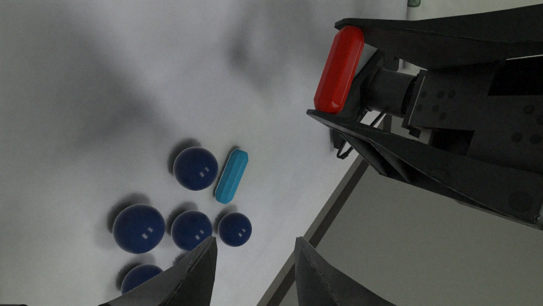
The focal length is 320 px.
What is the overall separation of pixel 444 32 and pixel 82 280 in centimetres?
27.2

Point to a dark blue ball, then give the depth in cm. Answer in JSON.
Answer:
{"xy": [201, 163], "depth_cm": 23.4}

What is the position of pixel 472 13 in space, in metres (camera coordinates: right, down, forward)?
(0.312, -0.217, 0.501)

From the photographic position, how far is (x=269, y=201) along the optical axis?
0.396 meters

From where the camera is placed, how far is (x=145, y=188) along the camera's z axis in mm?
238

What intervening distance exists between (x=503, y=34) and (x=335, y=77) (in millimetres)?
81

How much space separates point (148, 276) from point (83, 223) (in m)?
0.063

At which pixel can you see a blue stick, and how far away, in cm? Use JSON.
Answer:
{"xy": [237, 171], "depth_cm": 29.4}

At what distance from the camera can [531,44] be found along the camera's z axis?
0.497ft

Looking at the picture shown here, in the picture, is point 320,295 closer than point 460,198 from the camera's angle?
Yes

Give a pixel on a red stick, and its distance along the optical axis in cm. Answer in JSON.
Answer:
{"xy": [348, 59], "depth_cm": 18.1}

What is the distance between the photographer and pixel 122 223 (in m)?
0.209

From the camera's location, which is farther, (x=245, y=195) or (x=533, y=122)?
(x=245, y=195)

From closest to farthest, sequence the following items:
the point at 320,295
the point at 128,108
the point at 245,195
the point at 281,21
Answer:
the point at 320,295 → the point at 128,108 → the point at 281,21 → the point at 245,195

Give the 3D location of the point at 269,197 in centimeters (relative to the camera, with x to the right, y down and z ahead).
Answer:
(-0.2, 5.4, 39.3)

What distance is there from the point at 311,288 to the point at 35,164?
16.1cm

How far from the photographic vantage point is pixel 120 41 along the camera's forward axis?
0.187 m

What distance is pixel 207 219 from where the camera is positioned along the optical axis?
0.267m

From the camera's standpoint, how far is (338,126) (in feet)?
0.624

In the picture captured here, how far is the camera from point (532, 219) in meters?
0.134
